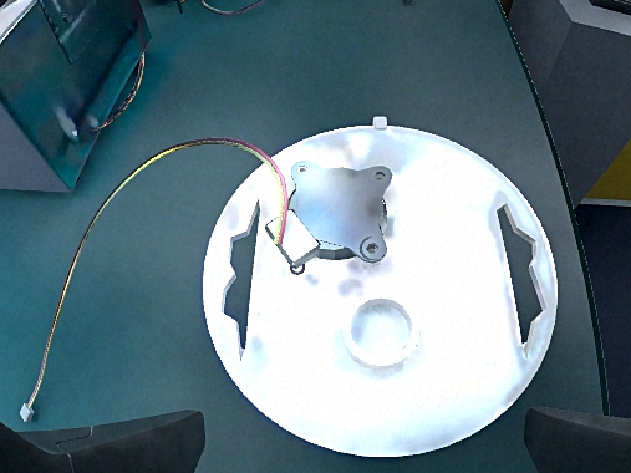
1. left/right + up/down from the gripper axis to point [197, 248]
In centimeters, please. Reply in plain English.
You'd move 7.1 cm left and 5.0 cm up.
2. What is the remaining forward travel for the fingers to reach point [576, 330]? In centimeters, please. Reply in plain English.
Approx. 5.4 cm.
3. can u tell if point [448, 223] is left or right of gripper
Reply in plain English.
Confirmed: right.
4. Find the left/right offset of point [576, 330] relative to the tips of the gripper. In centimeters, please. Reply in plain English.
Close to 9.0 cm right.
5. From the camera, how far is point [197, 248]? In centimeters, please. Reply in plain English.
Point [197, 248] sits about 16.5 cm away.
